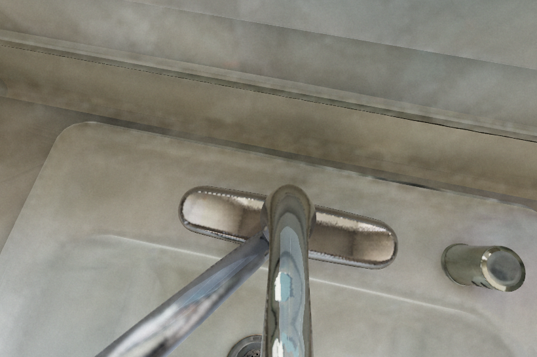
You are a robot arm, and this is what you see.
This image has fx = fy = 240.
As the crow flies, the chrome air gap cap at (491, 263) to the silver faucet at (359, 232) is 0.118 meters.
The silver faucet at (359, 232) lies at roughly 0.262 meters from the camera.
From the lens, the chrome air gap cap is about 0.218 meters away.
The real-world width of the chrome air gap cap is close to 0.041 meters.
